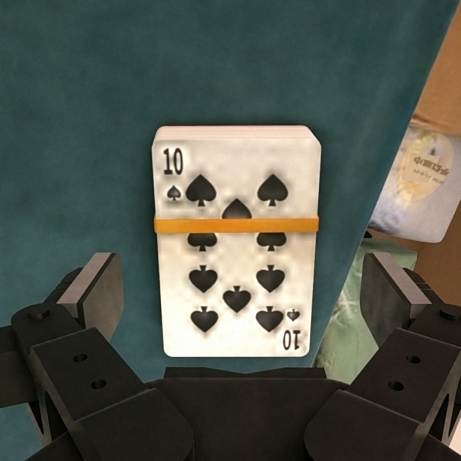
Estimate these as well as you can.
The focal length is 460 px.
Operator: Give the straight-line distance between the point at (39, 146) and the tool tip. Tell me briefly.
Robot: The point at (39, 146) sits 9.1 cm from the gripper's fingertips.
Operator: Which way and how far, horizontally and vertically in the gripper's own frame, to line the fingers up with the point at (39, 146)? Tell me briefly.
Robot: You'd move 7.6 cm left and 3.8 cm up.
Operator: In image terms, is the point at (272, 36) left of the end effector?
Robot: No.
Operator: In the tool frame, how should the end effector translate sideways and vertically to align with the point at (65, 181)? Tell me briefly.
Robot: Move the gripper 6.8 cm left and 2.5 cm up.
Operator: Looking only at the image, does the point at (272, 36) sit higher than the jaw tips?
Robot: Yes.
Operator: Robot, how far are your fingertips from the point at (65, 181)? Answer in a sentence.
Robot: The separation between the fingertips and the point at (65, 181) measures 7.9 cm.
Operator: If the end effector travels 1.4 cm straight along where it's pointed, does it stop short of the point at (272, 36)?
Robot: Yes.
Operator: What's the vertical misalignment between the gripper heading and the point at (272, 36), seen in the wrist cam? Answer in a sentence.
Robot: In the gripper's own frame, the point at (272, 36)'s up/down displacement from the approach line is 7.6 cm up.
